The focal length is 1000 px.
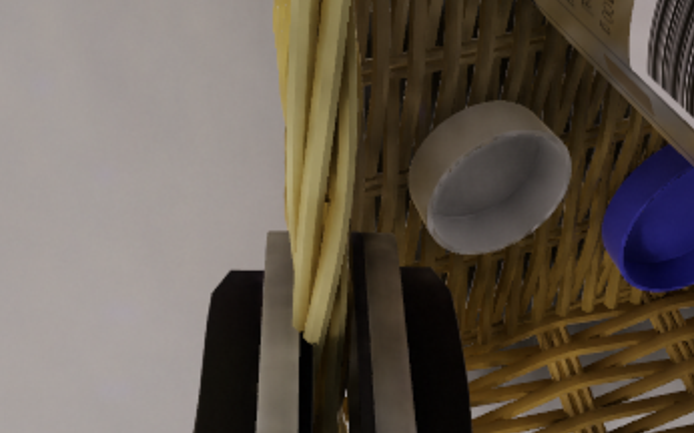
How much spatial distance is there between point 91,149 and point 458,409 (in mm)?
96

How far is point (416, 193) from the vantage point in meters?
0.19

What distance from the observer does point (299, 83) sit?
0.317 feet

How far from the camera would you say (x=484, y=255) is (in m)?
0.22

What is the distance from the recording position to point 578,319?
24.5 centimetres

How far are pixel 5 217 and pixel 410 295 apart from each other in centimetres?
9.3

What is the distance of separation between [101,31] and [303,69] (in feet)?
0.28

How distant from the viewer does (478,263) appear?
22.1 cm

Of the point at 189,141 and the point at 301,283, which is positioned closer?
the point at 301,283

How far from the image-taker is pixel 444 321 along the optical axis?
0.419ft

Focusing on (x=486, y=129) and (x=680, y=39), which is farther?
(x=486, y=129)

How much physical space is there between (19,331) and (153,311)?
2.8cm

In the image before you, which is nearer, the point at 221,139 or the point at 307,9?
the point at 307,9

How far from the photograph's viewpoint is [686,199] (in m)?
0.23

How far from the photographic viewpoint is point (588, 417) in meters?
0.23

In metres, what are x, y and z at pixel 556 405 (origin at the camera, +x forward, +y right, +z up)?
(0.287, 0.059, -0.053)

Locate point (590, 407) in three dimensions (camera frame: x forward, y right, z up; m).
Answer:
(0.239, 0.057, -0.045)
